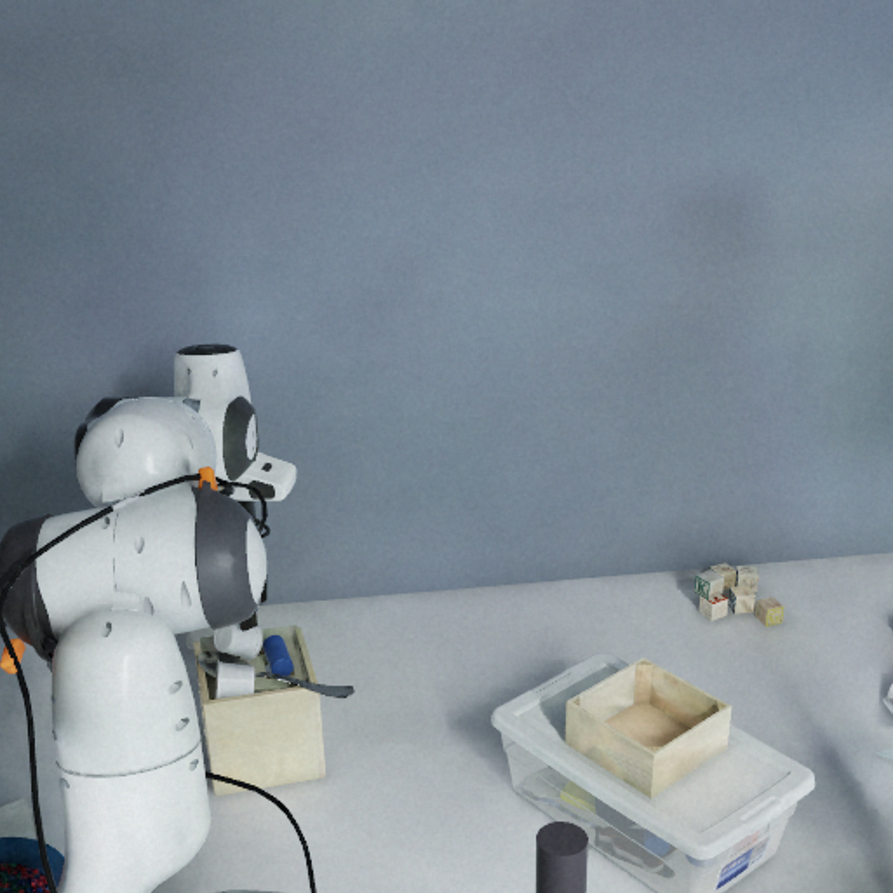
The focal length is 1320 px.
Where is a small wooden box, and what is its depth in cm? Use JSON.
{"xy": [662, 723], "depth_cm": 155.4}
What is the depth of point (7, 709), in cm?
182.1
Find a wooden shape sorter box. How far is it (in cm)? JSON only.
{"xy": [255, 726], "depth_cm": 161.0}
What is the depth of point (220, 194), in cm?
171.7
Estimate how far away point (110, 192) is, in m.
1.701
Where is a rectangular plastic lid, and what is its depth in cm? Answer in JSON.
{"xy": [695, 819], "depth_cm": 141.1}
